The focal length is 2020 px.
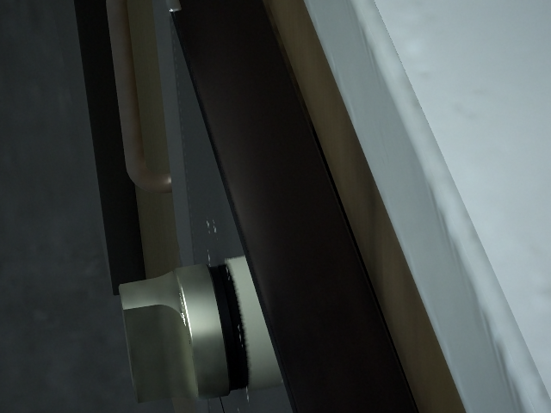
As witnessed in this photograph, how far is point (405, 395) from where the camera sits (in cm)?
45.1

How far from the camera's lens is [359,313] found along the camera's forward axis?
47.4 centimetres

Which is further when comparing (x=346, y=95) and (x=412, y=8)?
(x=346, y=95)

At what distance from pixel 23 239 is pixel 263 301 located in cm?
122.0

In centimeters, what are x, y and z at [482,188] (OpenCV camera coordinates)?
(2.9, -0.3, 28.8)

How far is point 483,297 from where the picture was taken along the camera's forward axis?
0.271 metres

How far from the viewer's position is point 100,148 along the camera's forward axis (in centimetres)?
134.6

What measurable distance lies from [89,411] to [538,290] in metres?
1.269

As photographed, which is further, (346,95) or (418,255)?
(346,95)

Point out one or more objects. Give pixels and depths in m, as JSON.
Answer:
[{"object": "metallic cylinder", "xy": [176, 317], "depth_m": 0.551}]

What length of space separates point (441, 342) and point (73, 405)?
1.242 metres

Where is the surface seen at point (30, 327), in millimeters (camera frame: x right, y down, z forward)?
(-194, 96, 1596)

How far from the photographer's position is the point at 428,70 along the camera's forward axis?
31.1 cm

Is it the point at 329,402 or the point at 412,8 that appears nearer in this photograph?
the point at 412,8

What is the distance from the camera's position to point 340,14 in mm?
342

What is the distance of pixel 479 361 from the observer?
0.278m

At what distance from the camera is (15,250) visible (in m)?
1.671

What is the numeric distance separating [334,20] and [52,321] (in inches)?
50.03
